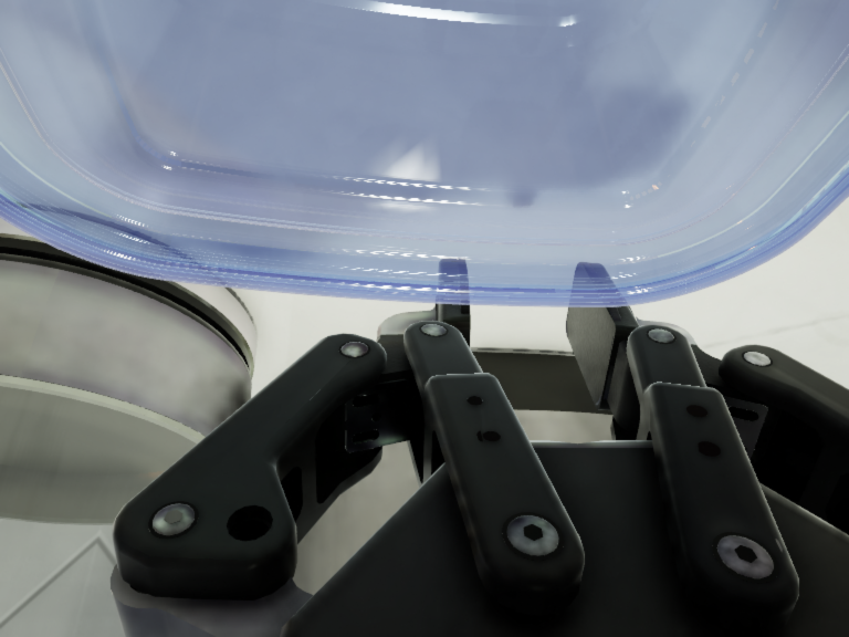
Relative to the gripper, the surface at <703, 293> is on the right.
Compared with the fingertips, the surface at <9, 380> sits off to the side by fourteen centimetres to the left.
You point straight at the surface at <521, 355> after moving three centimetres to the right and eight centimetres down.
